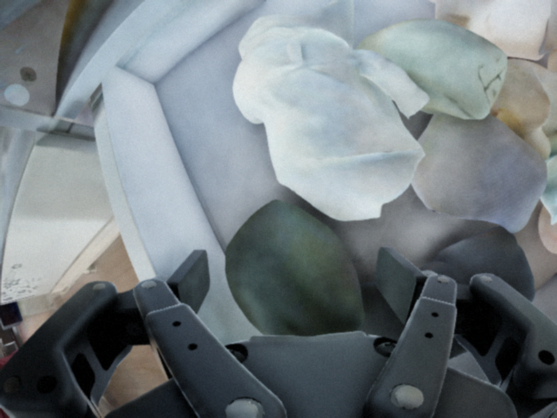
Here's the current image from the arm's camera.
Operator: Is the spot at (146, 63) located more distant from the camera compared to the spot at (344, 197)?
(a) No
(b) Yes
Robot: (b)
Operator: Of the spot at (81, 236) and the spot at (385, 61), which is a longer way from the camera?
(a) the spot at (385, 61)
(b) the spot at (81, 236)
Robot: (b)
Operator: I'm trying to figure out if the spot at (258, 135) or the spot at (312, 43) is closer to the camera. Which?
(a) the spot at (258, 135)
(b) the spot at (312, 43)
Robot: (b)
